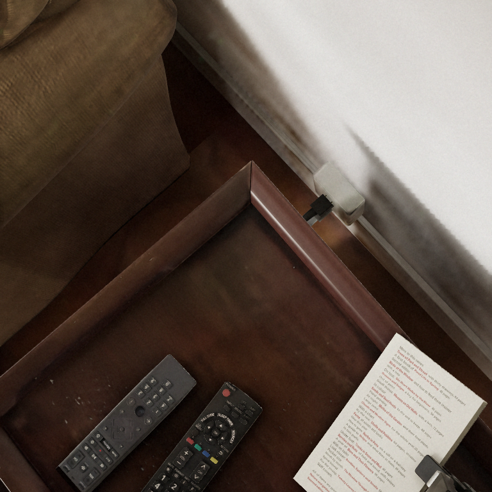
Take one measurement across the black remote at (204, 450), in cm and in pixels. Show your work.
Real span ≈ 5.0 cm
Edge pixels: (184, 435), (222, 464)
Span in pixels = sqrt((222 - 184)^2 + (464 - 435)^2) = 48 px
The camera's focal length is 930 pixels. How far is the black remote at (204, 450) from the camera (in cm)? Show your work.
Depth = focal length * real span / span in pixels = 930 * 5.0 / 48 = 96.9 cm
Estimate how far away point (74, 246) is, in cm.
156.5
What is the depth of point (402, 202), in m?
1.105
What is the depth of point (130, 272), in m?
1.005
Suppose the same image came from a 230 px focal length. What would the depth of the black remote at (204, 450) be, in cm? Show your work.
Depth = focal length * real span / span in pixels = 230 * 5.0 / 48 = 24.0 cm
